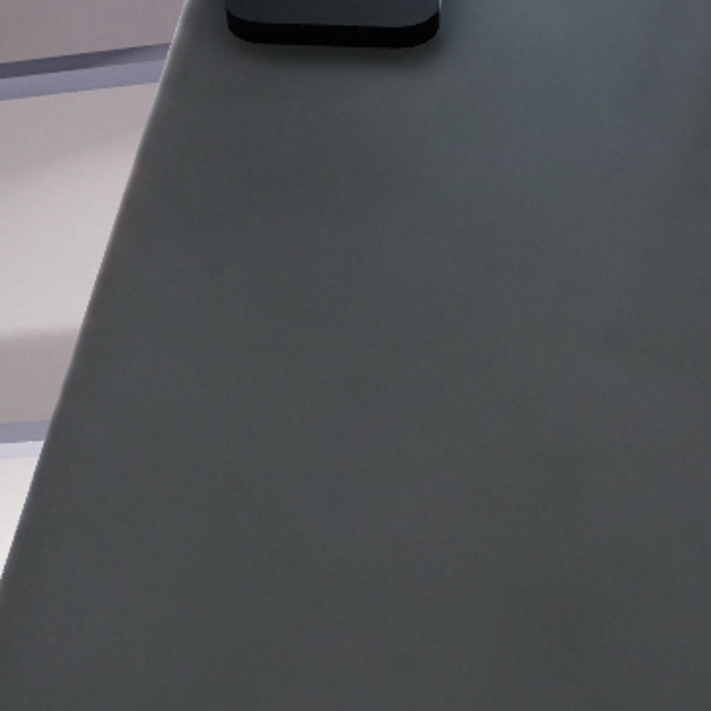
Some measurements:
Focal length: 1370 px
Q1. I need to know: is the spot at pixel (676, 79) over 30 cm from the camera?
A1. No

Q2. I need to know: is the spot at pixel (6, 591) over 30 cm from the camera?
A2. No

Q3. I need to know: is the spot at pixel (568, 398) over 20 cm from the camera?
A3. No

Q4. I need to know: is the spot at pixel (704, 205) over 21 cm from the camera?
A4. No

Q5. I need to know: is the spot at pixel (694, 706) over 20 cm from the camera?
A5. No

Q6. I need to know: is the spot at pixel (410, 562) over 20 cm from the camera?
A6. No

